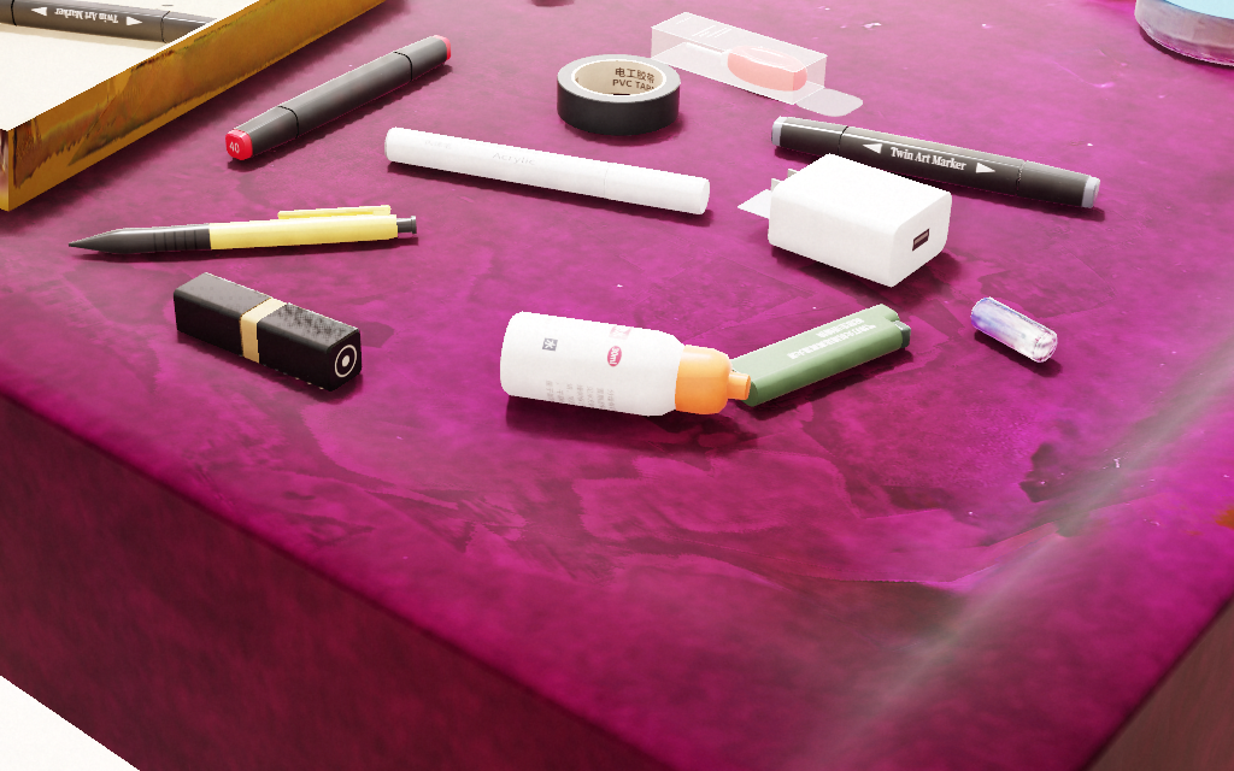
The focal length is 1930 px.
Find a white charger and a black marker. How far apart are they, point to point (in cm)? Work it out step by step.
White charger: at (851, 209), depth ≈ 77.4 cm
Black marker: at (971, 169), depth ≈ 84.8 cm
Gap across the image ≈ 6.6 cm
Depth gap = 84.8 - 77.4 = 7.4 cm
Straight-line distance = √(gap across the image² + depth gap²) = √(6.6² + 7.4²) = 9.9 cm
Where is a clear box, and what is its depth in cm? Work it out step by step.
Location: (791, 76)
Opposite edges: (652, 29), (824, 84)
Apparent span = √((824 - 652)² + (84 - 29)²) = 181 px
Actual span ≈ 9.2 cm
Depth = focal length · actual span / apparent span = 1930 · 9.2 / 181 = 98.1 cm
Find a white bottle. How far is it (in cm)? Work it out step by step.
Location: (592, 364)
Opposite edges: (501, 351), (677, 376)
Apparent span = √((677 - 501)² + (376 - 351)²) = 178 px
Actual span ≈ 6.3 cm
Depth = focal length · actual span / apparent span = 1930 · 6.3 / 178 = 68.3 cm
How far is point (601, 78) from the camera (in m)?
0.931
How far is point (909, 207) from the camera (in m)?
0.776
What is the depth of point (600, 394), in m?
0.679
